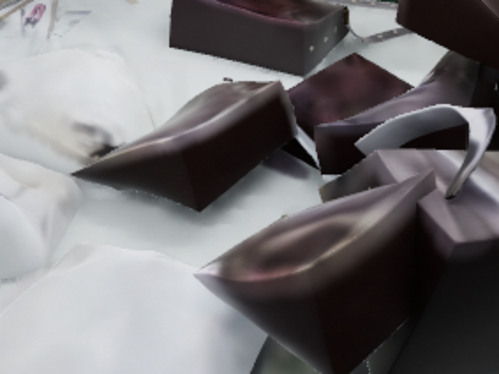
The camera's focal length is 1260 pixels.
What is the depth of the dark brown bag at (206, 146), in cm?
196.5
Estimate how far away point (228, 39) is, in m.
2.329
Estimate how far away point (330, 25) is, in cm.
235.3
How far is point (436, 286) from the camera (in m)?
1.438
